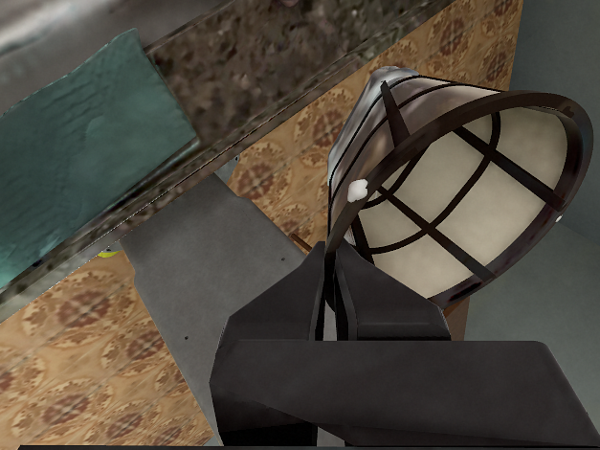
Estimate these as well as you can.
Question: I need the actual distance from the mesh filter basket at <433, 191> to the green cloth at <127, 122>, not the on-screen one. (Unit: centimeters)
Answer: Around 30.0 centimeters

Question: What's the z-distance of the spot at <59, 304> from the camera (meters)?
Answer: Around 1.534 meters

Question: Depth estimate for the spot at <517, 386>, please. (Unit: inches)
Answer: Around 2.8 inches

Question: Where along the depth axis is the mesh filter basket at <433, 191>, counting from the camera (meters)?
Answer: Around 0.208 meters

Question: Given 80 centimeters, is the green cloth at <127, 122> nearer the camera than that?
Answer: Yes

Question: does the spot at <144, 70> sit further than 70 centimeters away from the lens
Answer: No

